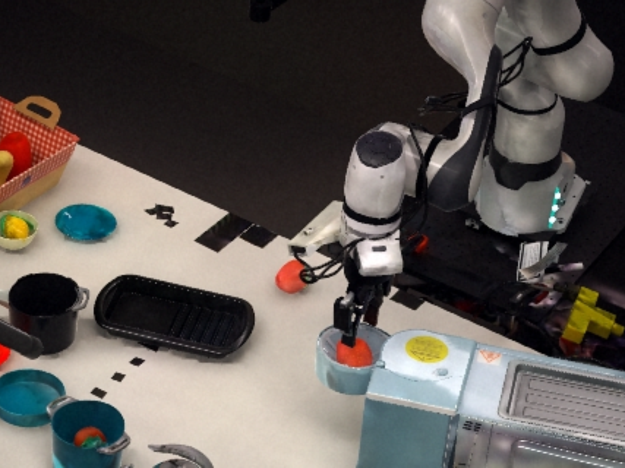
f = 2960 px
the black baking tray near (220, 316) depth (from camera)	4.82 m
the blue small plate near (101, 225) depth from viewpoint	4.99 m
the black container near (49, 312) z-depth	4.78 m
the blue small plate near (101, 225) distance from the black container near (49, 312)	0.26 m
depth to the spot at (114, 196)	5.07 m
